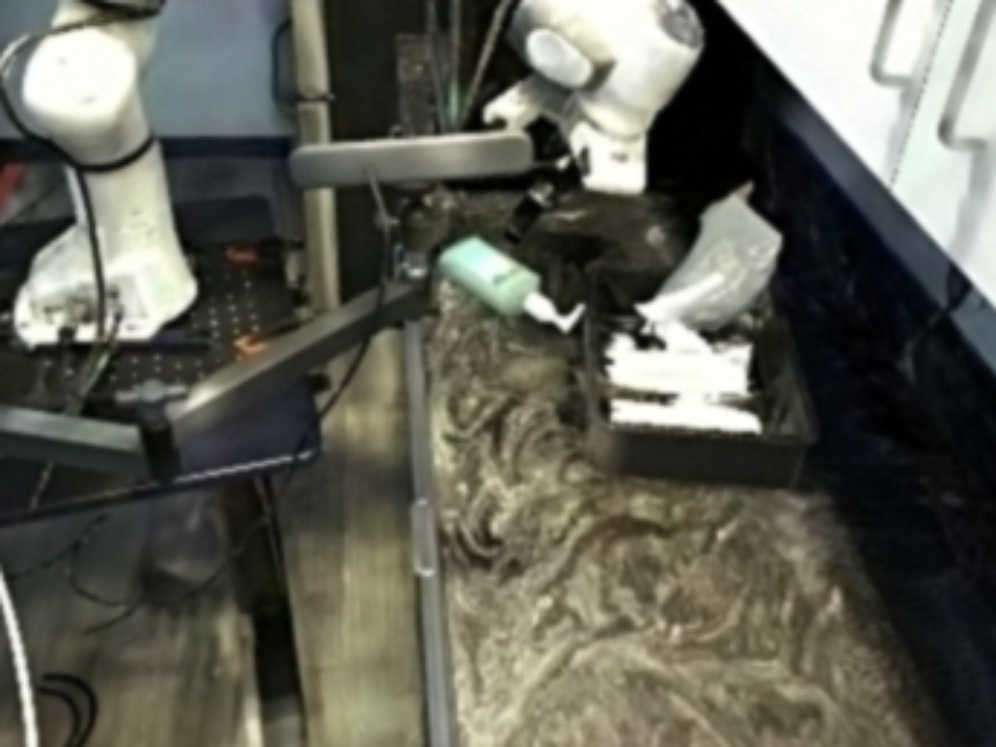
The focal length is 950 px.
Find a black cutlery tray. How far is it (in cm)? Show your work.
Location: (676, 456)
Opposite edges: (587, 374), (804, 374)
Size in pixels = 804 - 587 = 217 px
True size ≈ 24.4 cm
Distance from the camera = focal length × true size / size in pixels = 950 × 24.4 / 217 = 106.8 cm
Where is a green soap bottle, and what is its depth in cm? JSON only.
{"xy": [511, 285], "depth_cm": 122.7}
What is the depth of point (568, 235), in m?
1.41
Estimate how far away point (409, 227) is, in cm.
68.6
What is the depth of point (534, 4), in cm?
91.8
